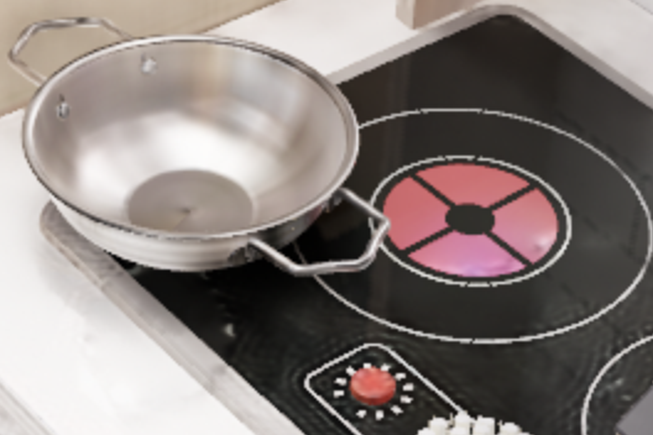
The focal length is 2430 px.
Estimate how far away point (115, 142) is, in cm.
72.8
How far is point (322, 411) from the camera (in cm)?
64.8
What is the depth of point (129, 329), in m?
0.678
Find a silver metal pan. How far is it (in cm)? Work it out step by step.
Location: (164, 166)
Edge pixels: (22, 126), (345, 175)
Span in pixels = √((345 − 22)² + (175 − 126)²) = 327 px
True span ≈ 9.4 cm
Depth = focal length × true span ÷ span in pixels = 2430 × 9.4 ÷ 327 = 69.9 cm
